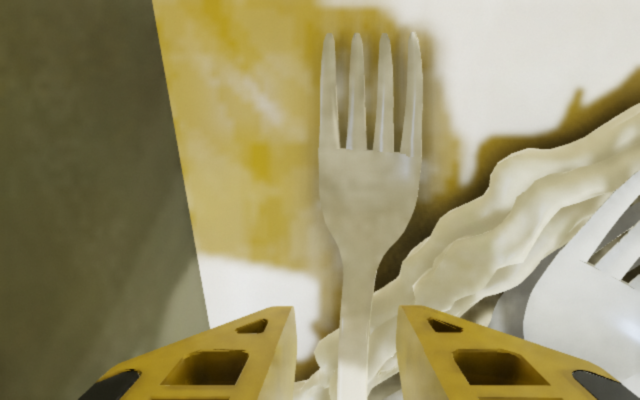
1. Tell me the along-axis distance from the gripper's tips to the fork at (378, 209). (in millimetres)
17 millimetres
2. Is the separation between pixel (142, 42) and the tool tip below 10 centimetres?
yep
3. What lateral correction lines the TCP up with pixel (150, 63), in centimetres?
left 4.7 centimetres
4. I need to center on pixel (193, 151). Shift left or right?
left
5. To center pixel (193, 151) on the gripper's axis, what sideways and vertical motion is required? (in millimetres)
left 41 millimetres, up 27 millimetres
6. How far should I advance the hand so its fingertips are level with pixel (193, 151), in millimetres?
35 millimetres
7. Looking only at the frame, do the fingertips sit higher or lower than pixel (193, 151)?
lower
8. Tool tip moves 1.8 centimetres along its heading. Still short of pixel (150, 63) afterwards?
yep
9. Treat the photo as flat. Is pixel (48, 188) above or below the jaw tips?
above
